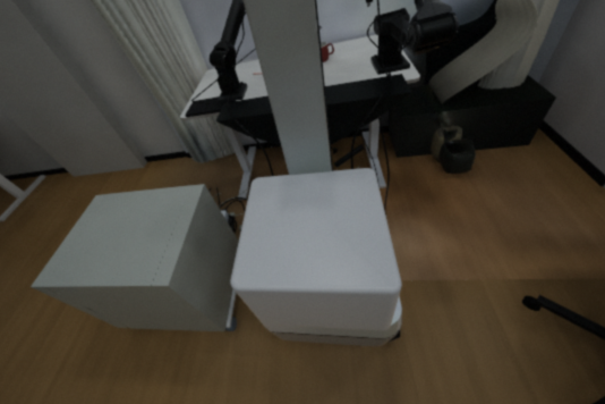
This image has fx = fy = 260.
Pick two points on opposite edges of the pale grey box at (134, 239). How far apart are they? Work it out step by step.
Physical size ≈ 68.7 cm
Edges: (133, 329), (136, 190)
Size in the image = √((136 − 133)² + (329 − 190)²) = 139 px
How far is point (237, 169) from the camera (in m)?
2.17
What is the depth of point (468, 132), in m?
1.64
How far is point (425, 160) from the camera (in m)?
1.77
